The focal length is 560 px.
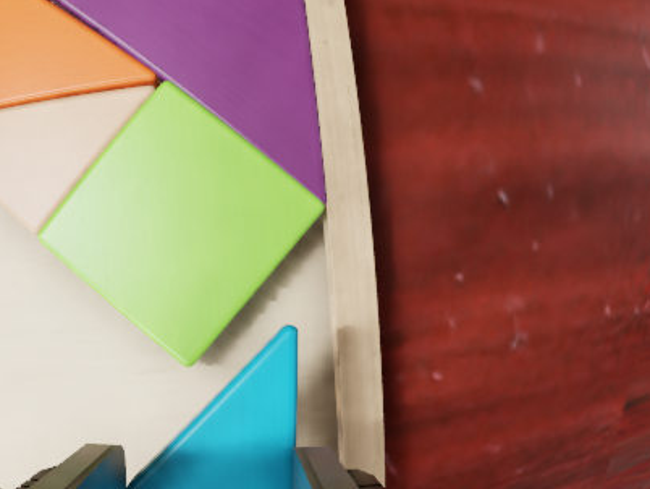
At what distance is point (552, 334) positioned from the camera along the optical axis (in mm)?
149

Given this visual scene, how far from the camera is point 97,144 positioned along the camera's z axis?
0.405ft

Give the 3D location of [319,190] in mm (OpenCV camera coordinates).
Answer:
(-1, -12, 129)

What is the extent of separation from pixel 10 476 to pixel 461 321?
5.04 inches

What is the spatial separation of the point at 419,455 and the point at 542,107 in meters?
0.103

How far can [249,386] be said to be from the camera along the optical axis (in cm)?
9.9

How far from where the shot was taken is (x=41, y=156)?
0.122m

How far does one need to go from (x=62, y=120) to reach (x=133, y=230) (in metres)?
0.033

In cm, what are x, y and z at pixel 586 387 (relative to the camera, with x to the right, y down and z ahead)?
(7.8, 4.0, 15.0)

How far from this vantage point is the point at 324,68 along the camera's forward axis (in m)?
0.132

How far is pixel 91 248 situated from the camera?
0.399 ft

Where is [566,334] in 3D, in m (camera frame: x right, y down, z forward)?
(0.070, 0.024, 0.150)

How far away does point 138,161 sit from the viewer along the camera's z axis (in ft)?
0.407

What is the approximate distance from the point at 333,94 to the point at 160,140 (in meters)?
0.042

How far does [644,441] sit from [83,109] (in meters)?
0.187

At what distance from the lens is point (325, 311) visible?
13.7cm

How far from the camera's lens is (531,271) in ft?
0.491
